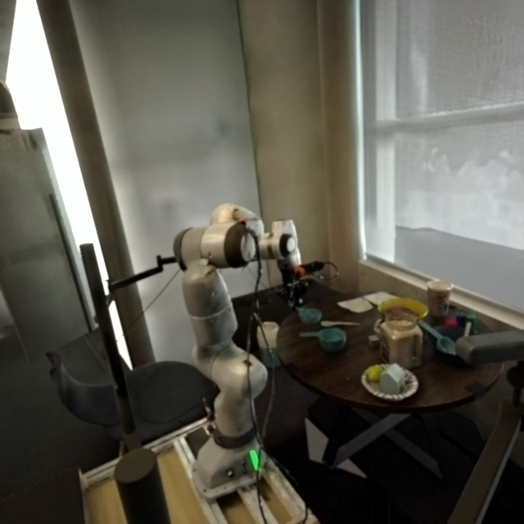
**Question:** Looking at this photo, what's the depth of the light blue milk carton, in centimeters? Return JSON.
**Answer:** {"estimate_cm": 100}

**Question:** how far away is the blue measuring scoop @ 314,315 from the light blue milk carton @ 394,372
I need it in centimeters. Return JSON.
**Answer:** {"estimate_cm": 42}

**Question:** The white patterned paper cup @ 440,301: how long, in centimeters? Return JSON.
**Answer:** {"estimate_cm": 15}

